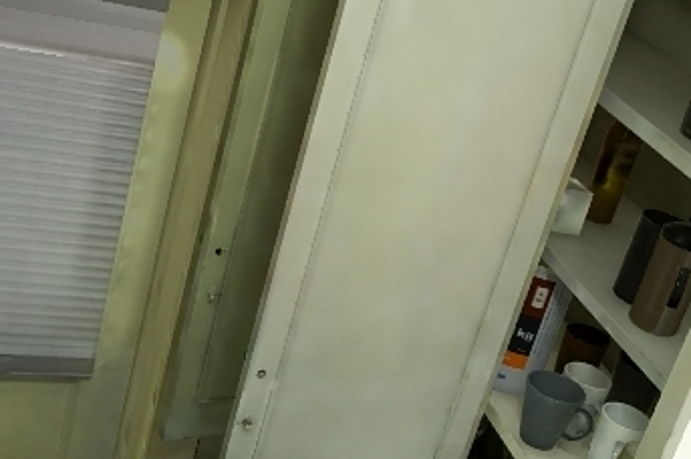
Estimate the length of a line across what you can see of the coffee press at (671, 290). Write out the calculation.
Physical size ≈ 6.9 cm
Edges: (643, 278), (690, 298)
Size in pixels = √((690 − 643)² + (298 − 278)²) = 51 px
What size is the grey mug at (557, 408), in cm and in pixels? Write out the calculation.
Physical size ≈ 11.1 cm
Edges: (557, 372), (557, 442)
Size in pixels = 442 − 372 = 70 px
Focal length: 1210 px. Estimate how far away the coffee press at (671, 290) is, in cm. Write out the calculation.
Depth = focal length × physical size / size in pixels = 1210 × 6.9 / 51 = 163.7 cm
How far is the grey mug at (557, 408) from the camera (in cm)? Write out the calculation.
Depth = focal length × physical size / size in pixels = 1210 × 11.1 / 70 = 191.9 cm
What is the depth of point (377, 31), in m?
1.520
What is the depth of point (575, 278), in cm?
175.6
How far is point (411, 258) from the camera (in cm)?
171.9
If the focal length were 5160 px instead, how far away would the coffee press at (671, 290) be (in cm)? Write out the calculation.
Depth = focal length × physical size / size in pixels = 5160 × 6.9 / 51 = 698.1 cm
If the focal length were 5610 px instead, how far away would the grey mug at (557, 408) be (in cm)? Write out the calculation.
Depth = focal length × physical size / size in pixels = 5610 × 11.1 / 70 = 889.6 cm
